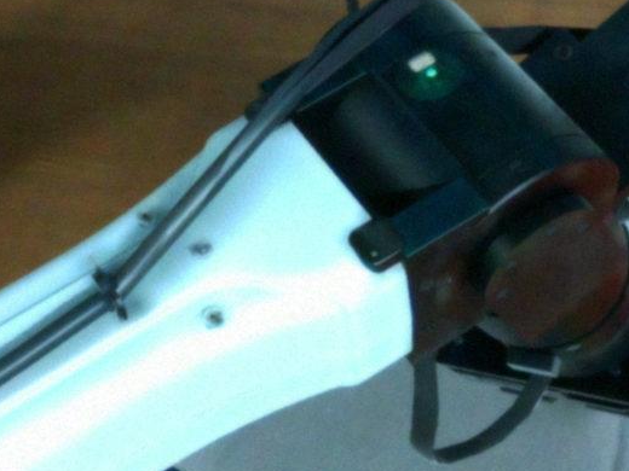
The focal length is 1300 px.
Query: From the camera's point of view, how much farther is the spot at <428, 379> than the spot at <74, 263>, in inches?
Result: 3.8
Query: How far away from the viewer does the spot at <617, 397> sit, in inches?
Result: 18.4
Query: Determine whether the spot at <70, 191> or the spot at <518, 207> is closer to the camera.
Result: spot at <518, 207>
Query: The spot at <133, 115> is how far from the camera, in inches?
Result: 33.2
